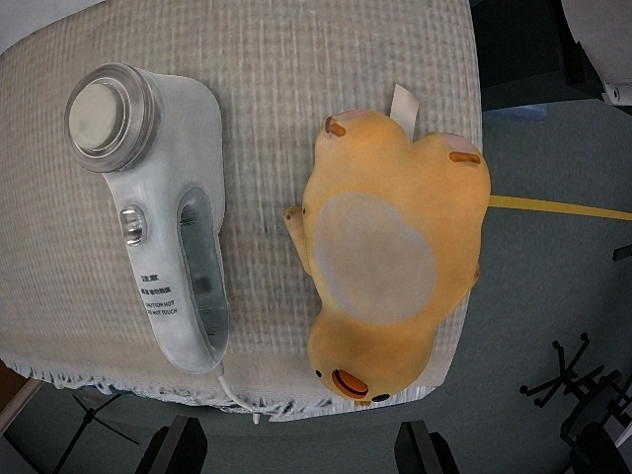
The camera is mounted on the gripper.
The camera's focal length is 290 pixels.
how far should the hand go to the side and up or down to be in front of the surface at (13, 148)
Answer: 31.6 cm to the left; 13.6 cm up
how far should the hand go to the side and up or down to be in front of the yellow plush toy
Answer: 4.5 cm to the right; 3.5 cm up
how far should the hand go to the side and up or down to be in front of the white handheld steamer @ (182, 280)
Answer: 6.6 cm to the left; 3.0 cm up
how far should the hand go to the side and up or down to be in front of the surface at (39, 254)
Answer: 29.3 cm to the left; 1.8 cm up
